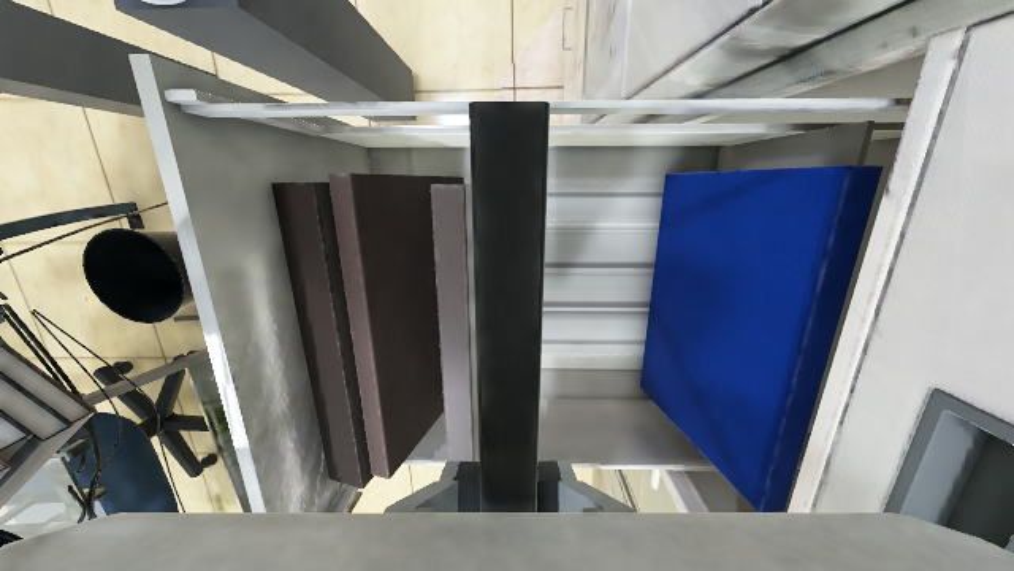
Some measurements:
the brown bound folder at pixel x=333, y=386 long side: 300 millimeters
less depth (the blue folder at pixel x=745, y=298 vs the open grey file drawer at pixel x=276, y=429): The open grey file drawer
the black bound folder at pixel x=518, y=219/the brown bound folder at pixel x=333, y=386 farther from lens: The brown bound folder
